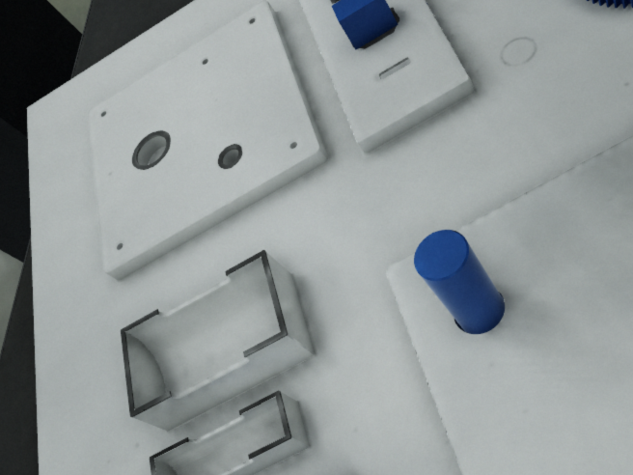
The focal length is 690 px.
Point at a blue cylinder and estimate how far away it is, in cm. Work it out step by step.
Pixel: (436, 261)
Endpoints: (438, 298), (482, 265)
Size in the image = √((482 − 438)² + (298 − 265)²) = 55 px
Physical size ≈ 1.5 cm
Depth = focal length × physical size / size in the image = 690 × 1.5 / 55 = 18.8 cm
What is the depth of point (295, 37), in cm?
33.3
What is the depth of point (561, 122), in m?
0.254
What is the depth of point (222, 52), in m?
0.336
